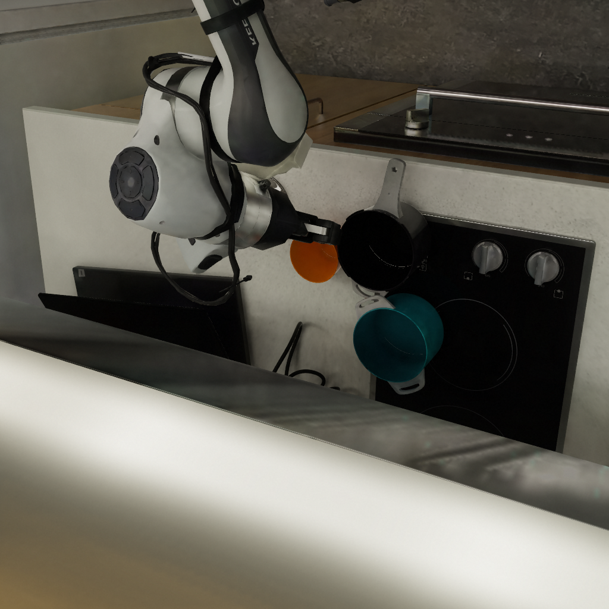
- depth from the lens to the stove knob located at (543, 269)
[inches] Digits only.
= 43.9
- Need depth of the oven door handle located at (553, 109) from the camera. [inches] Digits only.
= 53.1
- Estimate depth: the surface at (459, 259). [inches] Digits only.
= 46.7
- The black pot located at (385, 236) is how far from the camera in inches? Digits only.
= 48.4
